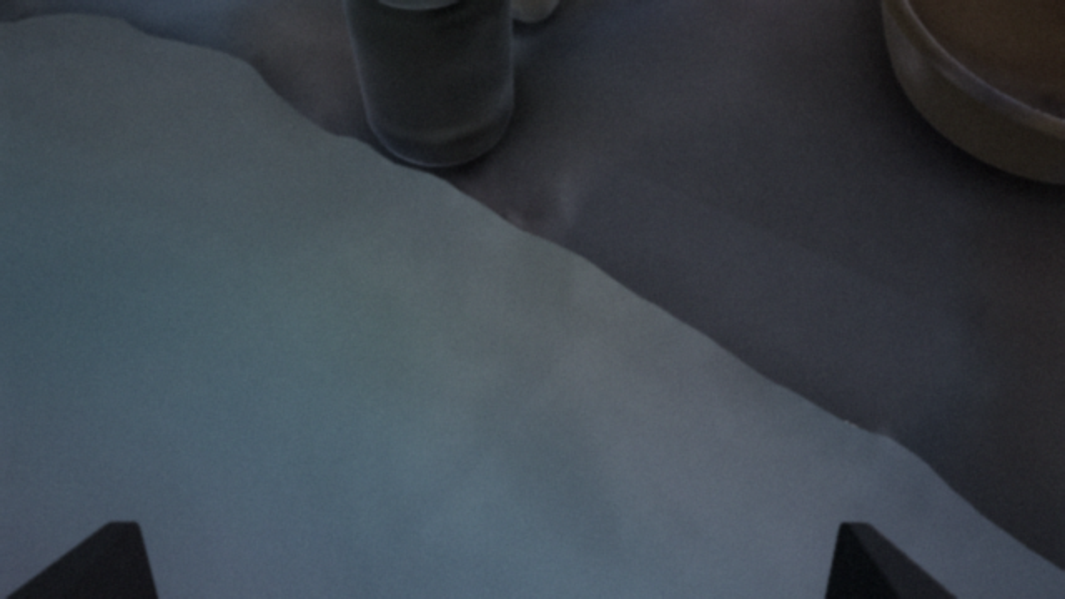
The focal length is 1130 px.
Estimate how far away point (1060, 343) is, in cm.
35.6
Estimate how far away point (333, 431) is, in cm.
23.0
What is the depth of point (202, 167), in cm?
31.1
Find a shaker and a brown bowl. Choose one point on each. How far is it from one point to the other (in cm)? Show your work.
Shaker: pixel (423, 107), depth ≈ 35.4 cm
Brown bowl: pixel (975, 125), depth ≈ 35.5 cm
Difference in the image plane ≈ 17.4 cm
Depth difference = 35.5 - 35.4 = 0.1 cm
Distance = √(difference in the image plane² + depth difference²) = √(17.4² + 0.1²) = 17.4 cm
